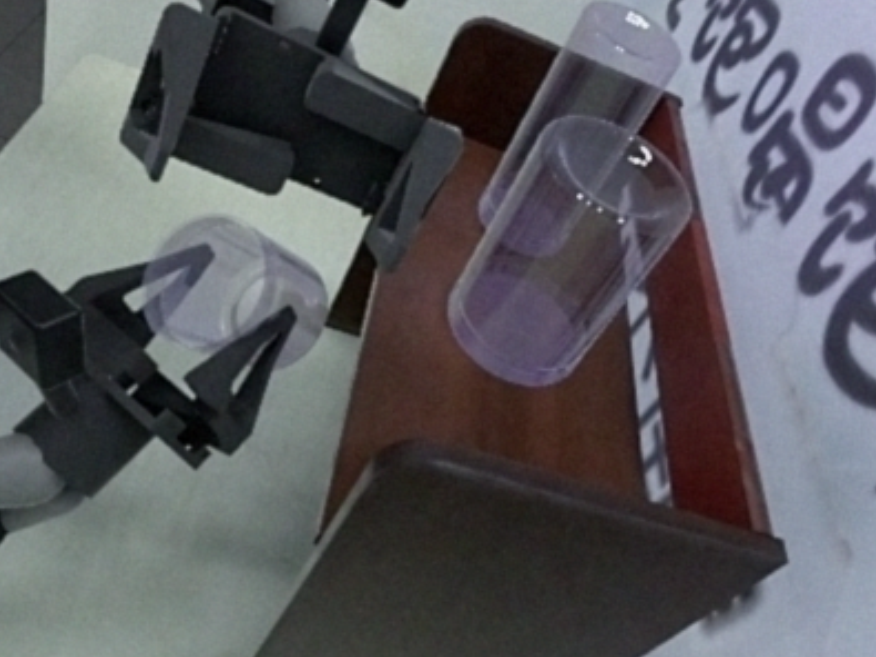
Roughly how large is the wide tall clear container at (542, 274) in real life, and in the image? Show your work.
Physical span: about 16.8 cm
Edge pixels: (476, 361), (642, 139)
Span in pixels = sqrt((642 - 476)^2 + (361 - 139)^2) = 277 px
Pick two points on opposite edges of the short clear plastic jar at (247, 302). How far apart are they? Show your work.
Physical span: about 11.1 cm
Edge pixels: (152, 255), (318, 338)
Span in pixels = sqrt((318 - 152)^2 + (338 - 255)^2) = 186 px
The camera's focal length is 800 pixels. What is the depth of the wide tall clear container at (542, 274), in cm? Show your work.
Distance = focal length * physical span / span in pixels = 800 * 16.8 / 277 = 48.5 cm
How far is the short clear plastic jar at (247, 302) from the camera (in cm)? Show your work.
Distance = focal length * physical span / span in pixels = 800 * 11.1 / 186 = 47.7 cm
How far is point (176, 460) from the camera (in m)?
0.676
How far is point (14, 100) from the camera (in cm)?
188.6
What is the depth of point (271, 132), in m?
0.379
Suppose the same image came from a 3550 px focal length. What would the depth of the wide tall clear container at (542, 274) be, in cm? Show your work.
Distance = focal length * physical span / span in pixels = 3550 * 16.8 / 277 = 215.3 cm
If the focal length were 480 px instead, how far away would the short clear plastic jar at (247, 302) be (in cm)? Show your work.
Distance = focal length * physical span / span in pixels = 480 * 11.1 / 186 = 28.6 cm
